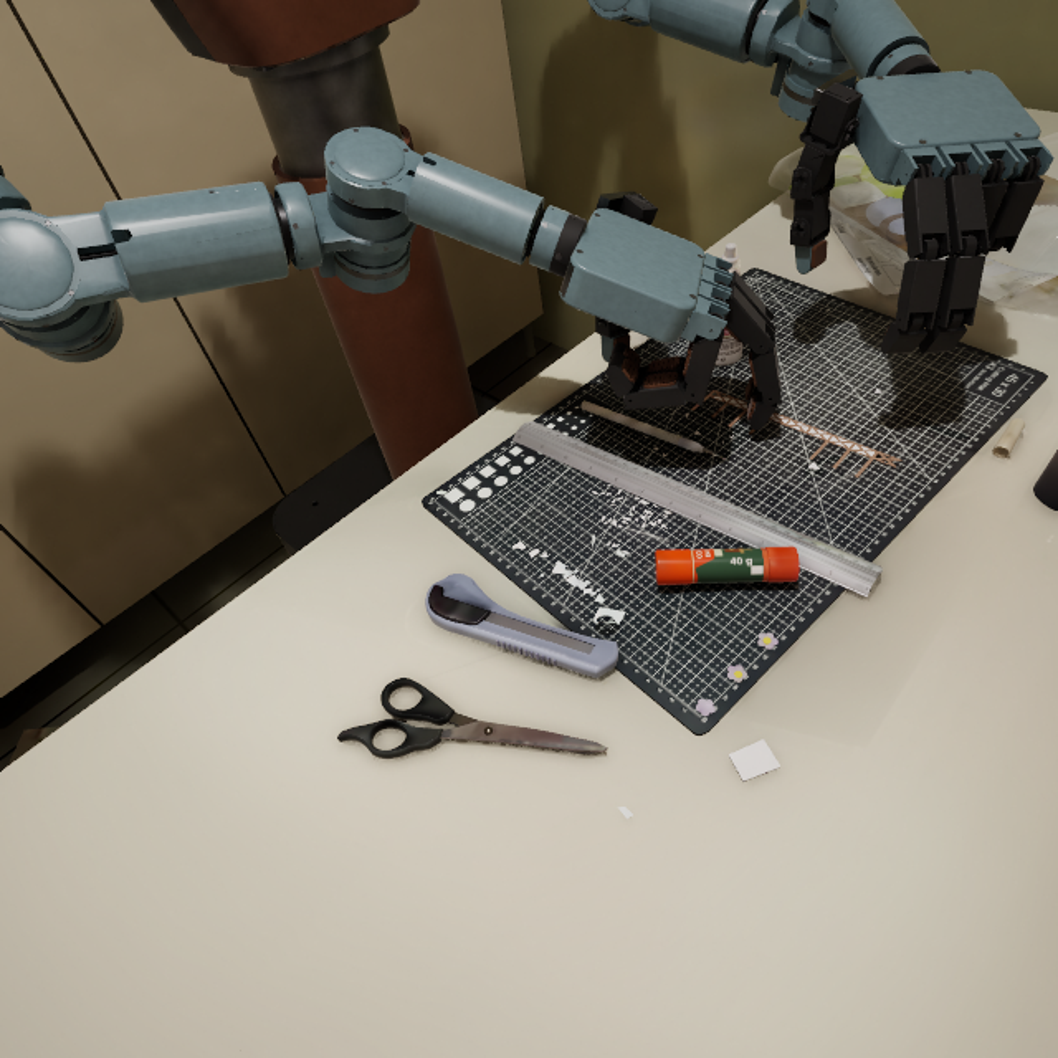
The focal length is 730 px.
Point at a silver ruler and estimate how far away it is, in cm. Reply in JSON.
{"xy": [759, 533], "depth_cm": 53.4}
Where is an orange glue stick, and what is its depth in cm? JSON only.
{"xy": [739, 561], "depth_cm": 49.6}
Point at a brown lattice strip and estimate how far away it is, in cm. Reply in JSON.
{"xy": [838, 440], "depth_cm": 59.0}
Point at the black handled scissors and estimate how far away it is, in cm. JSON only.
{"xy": [430, 736], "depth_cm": 46.3}
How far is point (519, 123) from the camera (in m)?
1.577
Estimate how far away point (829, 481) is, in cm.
56.5
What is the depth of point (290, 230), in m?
0.522
